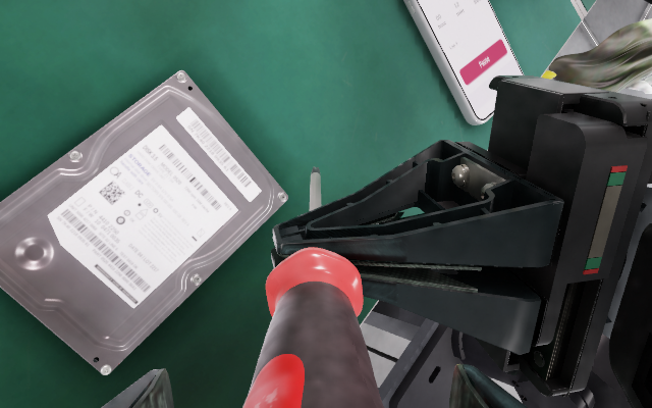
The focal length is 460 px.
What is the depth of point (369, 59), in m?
0.359
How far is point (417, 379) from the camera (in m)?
0.356
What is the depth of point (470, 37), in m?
0.393
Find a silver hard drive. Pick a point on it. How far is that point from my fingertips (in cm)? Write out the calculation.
Where the fingertips would meet: pixel (309, 395), depth ≈ 9.3 cm
Silver hard drive: pixel (194, 179), depth ≈ 26.8 cm
Ahead = object depth - fingertip depth = 26.8 - 9.3 = 17.5 cm
Right of the fingertips ≈ -7.4 cm
Down from the fingertips ≈ -5.4 cm
Distance = sqrt(ahead^2 + right^2 + down^2) = sqrt(17.5^2 + (-7.4)^2 + (-5.4)^2) = 19.8 cm
